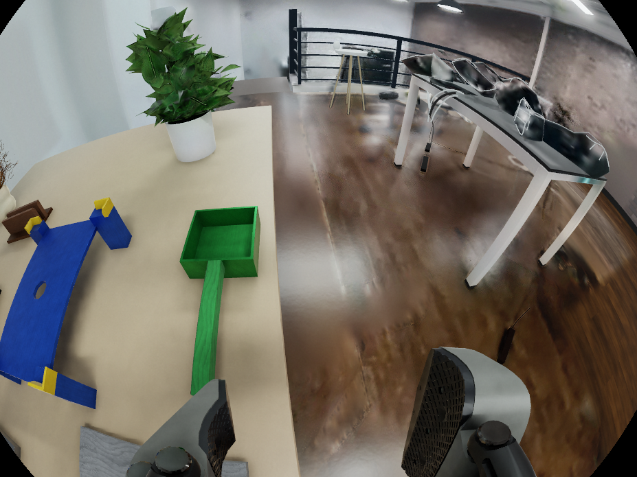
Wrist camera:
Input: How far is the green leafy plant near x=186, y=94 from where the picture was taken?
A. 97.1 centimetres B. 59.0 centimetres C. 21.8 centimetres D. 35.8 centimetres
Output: D
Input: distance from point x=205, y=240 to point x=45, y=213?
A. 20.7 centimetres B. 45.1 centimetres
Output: B
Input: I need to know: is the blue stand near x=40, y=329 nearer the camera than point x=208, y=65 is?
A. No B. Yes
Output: B
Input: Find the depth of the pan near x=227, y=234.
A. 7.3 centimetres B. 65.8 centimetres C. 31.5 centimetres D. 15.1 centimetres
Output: C
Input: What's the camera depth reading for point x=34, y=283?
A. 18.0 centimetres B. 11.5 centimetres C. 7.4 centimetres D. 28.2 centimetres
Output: A
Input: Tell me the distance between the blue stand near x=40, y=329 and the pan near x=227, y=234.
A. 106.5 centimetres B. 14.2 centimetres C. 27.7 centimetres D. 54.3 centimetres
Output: C
